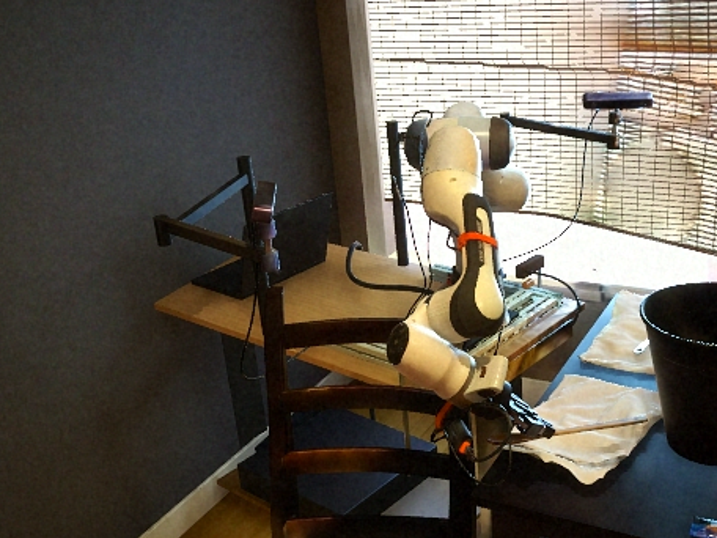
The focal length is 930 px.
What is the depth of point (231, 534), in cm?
284.5
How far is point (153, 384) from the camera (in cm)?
268.3
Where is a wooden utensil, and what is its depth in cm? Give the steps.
Location: (639, 420)
Edges: (555, 433), (647, 418)
Size in the image = sqrt((647 - 555)^2 + (433 - 418)^2) = 93 px
Actual size: about 17.7 cm
Distance = focal length * actual size / size in the image = 930 * 17.7 / 93 = 177.0 cm
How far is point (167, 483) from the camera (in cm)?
279.0
